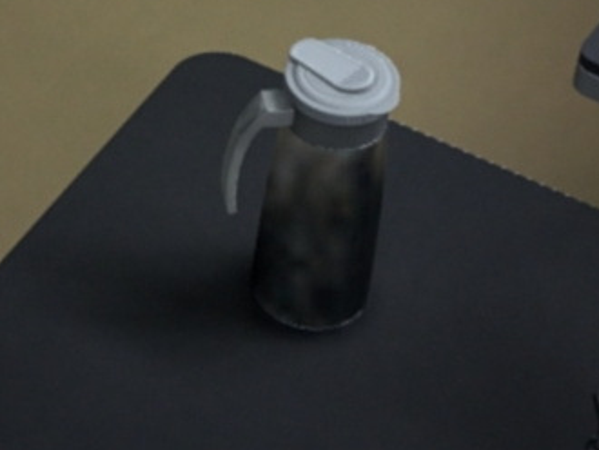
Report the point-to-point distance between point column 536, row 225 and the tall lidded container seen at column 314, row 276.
0.25 m
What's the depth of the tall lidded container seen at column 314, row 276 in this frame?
2.18 m
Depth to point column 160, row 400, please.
2.16 m
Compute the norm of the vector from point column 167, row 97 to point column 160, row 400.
0.35 m
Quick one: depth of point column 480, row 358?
2.22 m
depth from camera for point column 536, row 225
2.34 m
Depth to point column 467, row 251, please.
2.31 m
